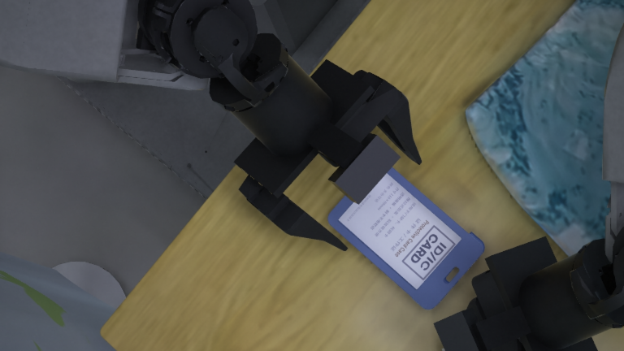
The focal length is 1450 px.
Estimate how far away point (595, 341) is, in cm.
111.8
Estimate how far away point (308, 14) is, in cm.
161.4
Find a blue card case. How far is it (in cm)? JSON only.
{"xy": [380, 231], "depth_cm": 113.7}
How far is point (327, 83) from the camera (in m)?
1.05
